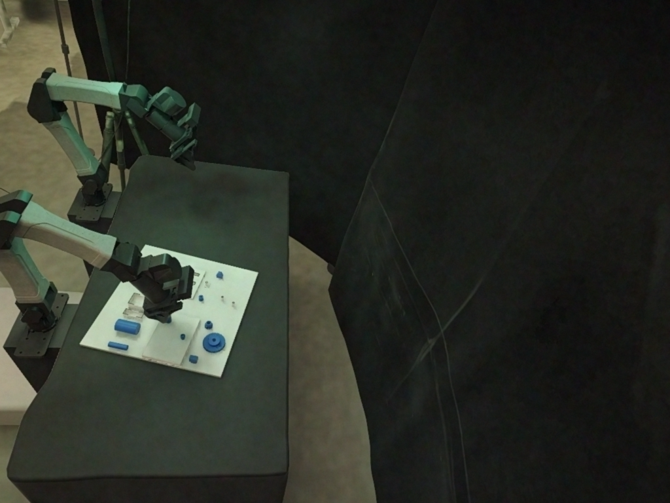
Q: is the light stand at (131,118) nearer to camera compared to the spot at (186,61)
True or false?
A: True.
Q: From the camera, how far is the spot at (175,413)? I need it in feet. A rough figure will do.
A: 3 ft.
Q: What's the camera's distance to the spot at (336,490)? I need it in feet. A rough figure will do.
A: 5 ft.
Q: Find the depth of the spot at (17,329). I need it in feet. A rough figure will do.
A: 4 ft.
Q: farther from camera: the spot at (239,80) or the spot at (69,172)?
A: The spot at (69,172).
